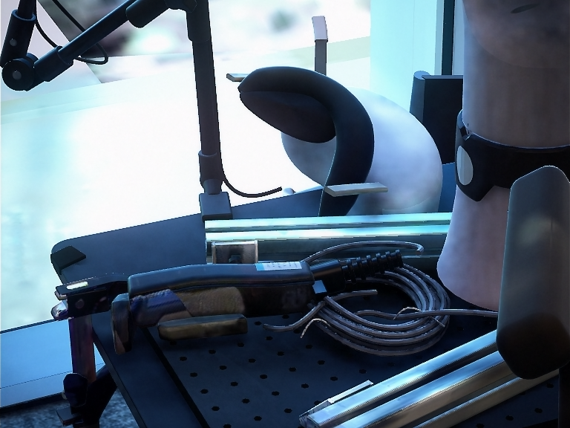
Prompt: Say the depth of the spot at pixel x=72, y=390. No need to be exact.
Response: 134 centimeters

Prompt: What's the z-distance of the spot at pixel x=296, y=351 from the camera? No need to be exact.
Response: 127 centimeters

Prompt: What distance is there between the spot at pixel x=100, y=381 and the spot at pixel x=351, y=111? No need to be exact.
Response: 34 centimeters

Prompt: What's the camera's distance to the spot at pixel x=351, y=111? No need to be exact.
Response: 144 centimeters

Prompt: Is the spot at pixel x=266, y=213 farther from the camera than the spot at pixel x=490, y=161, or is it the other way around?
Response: the spot at pixel x=266, y=213

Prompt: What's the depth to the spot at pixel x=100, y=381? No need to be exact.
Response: 136 centimeters

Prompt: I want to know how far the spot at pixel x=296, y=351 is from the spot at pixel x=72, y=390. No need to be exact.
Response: 21 centimeters

